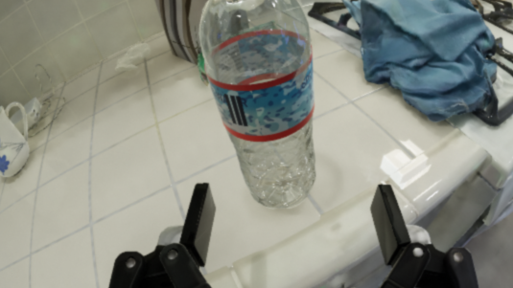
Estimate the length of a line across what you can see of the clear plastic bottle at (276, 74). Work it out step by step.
True size ≈ 5.7 cm
Endpoints: (210, 86), (313, 68)
Apparent size = √((313 − 210)² + (86 − 68)²) = 105 px
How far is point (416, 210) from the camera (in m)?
0.213
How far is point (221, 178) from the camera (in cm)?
26.3
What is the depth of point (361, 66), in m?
0.367
